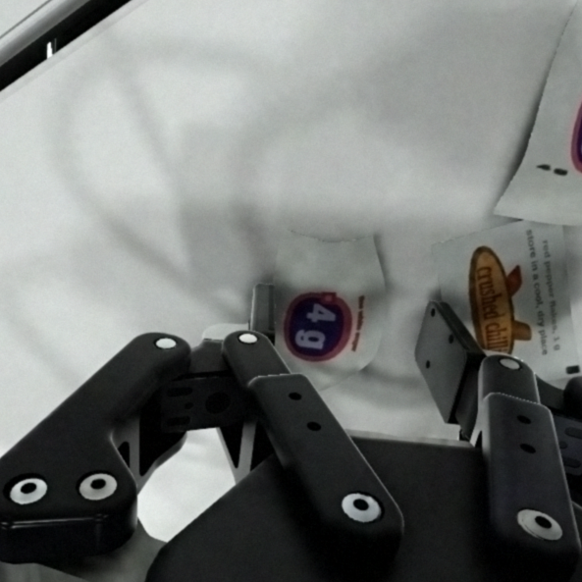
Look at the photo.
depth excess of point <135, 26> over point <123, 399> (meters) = 0.04
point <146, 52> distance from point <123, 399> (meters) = 0.10
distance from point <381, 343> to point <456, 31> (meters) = 0.09
